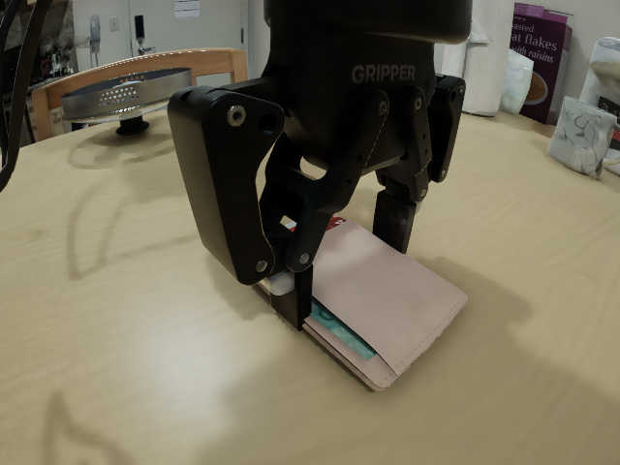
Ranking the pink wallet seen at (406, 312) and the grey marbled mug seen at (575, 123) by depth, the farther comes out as the grey marbled mug.
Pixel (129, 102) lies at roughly 12.4 inches from the camera.
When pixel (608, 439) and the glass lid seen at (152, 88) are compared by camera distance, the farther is the glass lid seen at (152, 88).
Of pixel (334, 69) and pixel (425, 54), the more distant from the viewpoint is pixel (425, 54).
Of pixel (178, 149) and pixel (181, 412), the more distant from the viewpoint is pixel (181, 412).
